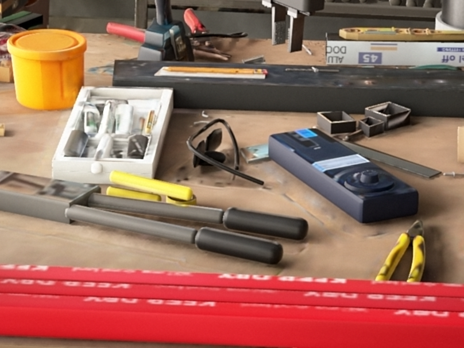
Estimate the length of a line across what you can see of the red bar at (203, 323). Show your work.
True size: about 5.1 cm
Endpoints: (203, 343), (205, 302)
Size in the image = sqrt((205 - 203)^2 + (343 - 302)^2) = 41 px
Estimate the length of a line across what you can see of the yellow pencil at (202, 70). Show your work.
True size: about 16.8 cm
Endpoints: (162, 69), (267, 72)
Size in the image = sqrt((267 - 162)^2 + (72 - 69)^2) = 105 px
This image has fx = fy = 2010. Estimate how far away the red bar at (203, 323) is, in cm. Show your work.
Depth = focal length * true size / size in the image = 2010 * 5.1 / 41 = 250.0 cm
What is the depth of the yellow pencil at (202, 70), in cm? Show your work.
Depth = focal length * true size / size in the image = 2010 * 16.8 / 105 = 321.6 cm
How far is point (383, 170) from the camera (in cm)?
283.1
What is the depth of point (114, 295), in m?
2.432
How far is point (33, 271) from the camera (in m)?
2.496
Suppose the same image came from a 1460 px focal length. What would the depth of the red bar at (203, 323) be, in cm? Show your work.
Depth = focal length * true size / size in the image = 1460 * 5.1 / 41 = 181.6 cm
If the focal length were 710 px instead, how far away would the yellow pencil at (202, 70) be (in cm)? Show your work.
Depth = focal length * true size / size in the image = 710 * 16.8 / 105 = 113.6 cm
